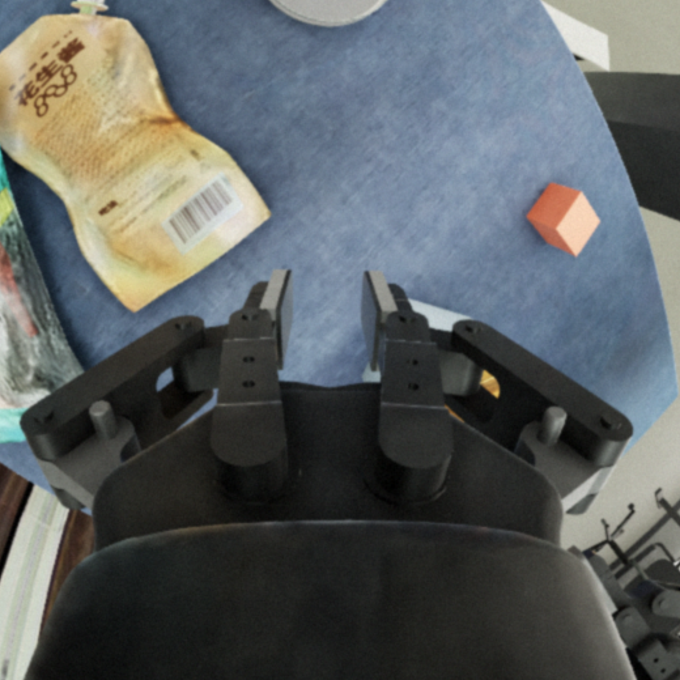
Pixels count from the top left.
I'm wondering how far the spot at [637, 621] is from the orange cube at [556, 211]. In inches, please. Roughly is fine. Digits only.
10
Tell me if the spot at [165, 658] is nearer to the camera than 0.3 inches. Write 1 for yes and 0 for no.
0
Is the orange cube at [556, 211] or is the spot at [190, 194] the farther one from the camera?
orange cube at [556, 211]
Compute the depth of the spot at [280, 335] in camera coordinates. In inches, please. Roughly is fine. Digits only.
5
